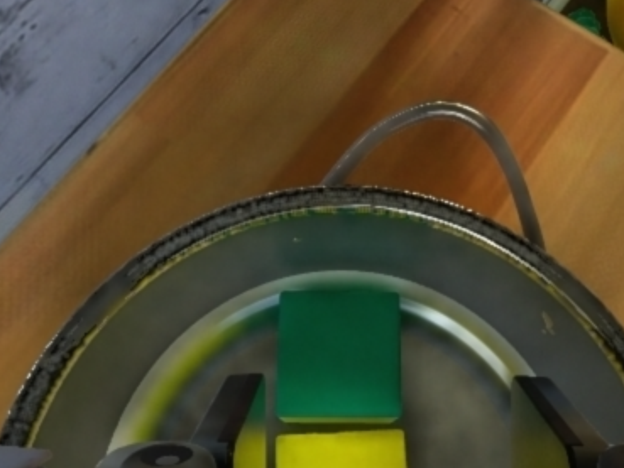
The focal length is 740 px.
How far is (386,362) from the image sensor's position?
0.17 meters

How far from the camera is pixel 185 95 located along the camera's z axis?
0.761 feet

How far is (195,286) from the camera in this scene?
17.3cm

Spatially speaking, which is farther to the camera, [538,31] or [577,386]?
[538,31]

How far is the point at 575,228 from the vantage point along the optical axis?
0.22m

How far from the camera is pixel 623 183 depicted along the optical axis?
8.65 inches

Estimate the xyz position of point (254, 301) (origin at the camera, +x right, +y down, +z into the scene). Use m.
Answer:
(-0.016, 0.018, 0.206)

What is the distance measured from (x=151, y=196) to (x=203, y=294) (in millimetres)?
52

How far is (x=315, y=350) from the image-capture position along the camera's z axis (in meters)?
0.18

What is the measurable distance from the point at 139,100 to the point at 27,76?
51 mm

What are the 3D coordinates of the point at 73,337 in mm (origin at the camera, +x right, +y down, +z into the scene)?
(-46, 20, 146)

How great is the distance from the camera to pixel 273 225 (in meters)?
0.16

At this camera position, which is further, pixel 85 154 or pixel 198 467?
pixel 85 154

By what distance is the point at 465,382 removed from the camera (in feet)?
0.67

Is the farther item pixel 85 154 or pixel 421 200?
pixel 85 154

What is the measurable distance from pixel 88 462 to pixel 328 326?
63 millimetres

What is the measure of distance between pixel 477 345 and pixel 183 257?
0.300 ft
